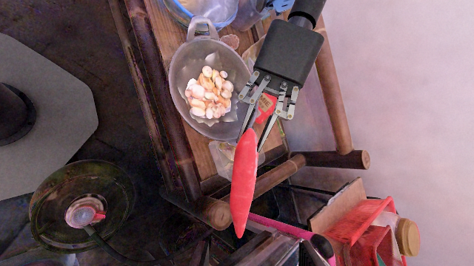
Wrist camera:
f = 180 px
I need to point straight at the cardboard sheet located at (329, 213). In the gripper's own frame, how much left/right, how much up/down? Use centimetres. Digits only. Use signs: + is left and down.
[-23.2, 14.1]

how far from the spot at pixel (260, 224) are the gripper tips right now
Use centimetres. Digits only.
34.5

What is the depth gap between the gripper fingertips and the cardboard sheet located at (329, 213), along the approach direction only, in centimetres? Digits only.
32.9

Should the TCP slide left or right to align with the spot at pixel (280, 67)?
right

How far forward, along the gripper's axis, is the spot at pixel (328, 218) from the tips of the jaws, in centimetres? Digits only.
32.4

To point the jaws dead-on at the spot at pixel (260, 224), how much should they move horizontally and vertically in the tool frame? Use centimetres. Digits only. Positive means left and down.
[-4.6, 15.9]

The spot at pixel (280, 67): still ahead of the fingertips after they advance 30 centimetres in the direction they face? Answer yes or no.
no

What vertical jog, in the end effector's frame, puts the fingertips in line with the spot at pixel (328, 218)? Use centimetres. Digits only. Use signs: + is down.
15.2

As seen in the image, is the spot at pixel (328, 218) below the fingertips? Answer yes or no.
no

